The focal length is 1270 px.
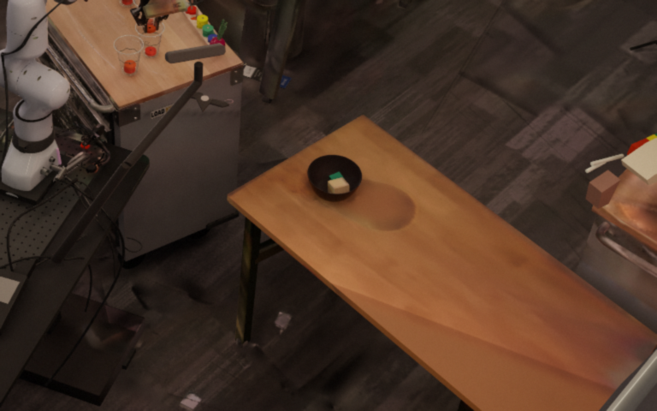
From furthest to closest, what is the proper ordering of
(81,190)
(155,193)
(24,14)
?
(155,193)
(81,190)
(24,14)

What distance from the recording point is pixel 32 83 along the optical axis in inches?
139.45

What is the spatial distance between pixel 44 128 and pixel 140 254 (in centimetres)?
90.8

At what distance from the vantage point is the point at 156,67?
13.384ft

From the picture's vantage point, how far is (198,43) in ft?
13.71

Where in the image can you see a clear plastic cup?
(128, 66)

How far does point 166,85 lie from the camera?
4.03m

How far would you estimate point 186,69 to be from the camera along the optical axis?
4084 millimetres

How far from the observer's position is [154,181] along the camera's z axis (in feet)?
14.01

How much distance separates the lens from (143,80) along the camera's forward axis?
4029 millimetres

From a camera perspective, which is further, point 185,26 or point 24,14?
point 185,26

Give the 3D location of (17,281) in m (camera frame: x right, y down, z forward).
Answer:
(-0.865, 0.210, 3.531)

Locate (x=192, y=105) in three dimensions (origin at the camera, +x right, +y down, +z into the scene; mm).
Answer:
(-444, -324, 4128)

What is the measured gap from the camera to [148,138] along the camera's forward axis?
348.7 cm

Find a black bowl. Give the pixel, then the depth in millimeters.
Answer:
(340,163), 4013 millimeters

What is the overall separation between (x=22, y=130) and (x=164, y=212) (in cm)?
83.5

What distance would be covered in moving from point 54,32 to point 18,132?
625 millimetres

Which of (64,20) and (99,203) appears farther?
(64,20)

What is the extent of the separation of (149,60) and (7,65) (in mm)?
651
